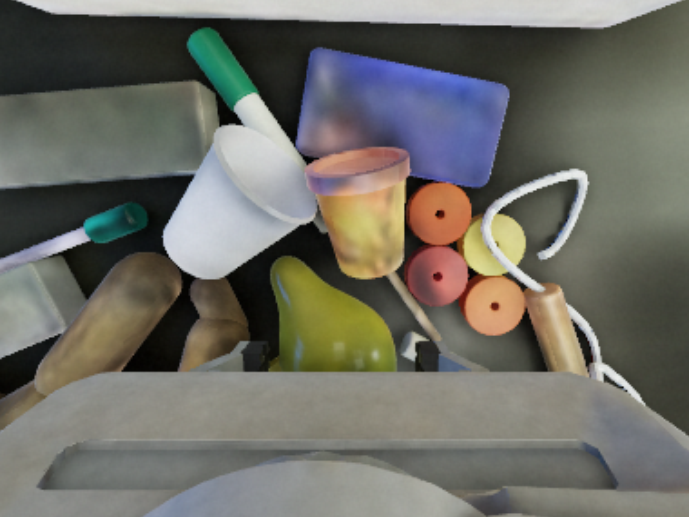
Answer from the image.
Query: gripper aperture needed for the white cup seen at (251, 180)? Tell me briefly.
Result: About 0.047 m across.
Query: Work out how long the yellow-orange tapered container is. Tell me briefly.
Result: Probably 0.067 m.
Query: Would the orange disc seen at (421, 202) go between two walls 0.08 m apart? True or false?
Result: true
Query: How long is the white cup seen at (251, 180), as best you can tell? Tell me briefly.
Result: Estimated 0.076 m.
